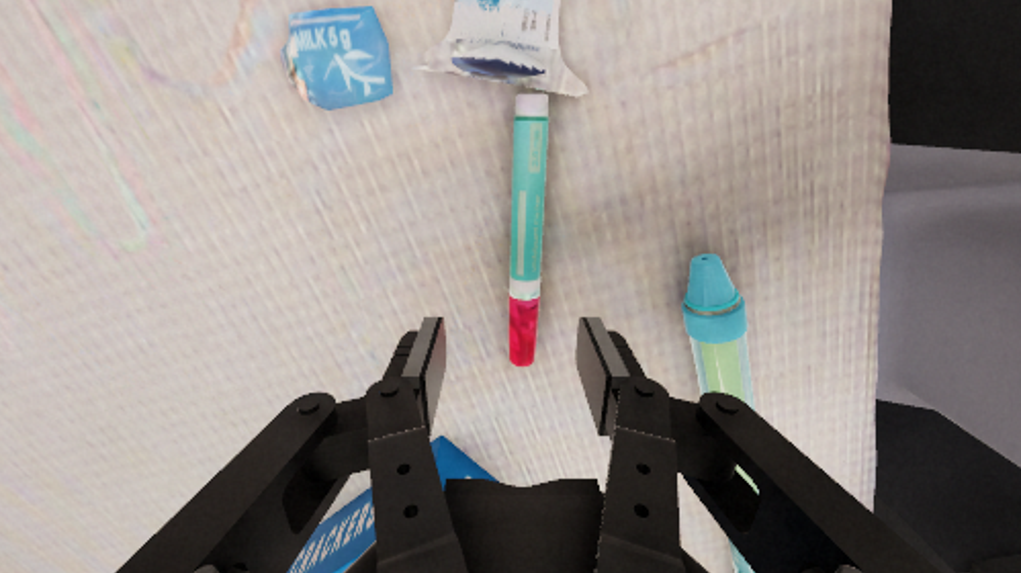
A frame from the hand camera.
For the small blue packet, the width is 50 mm.
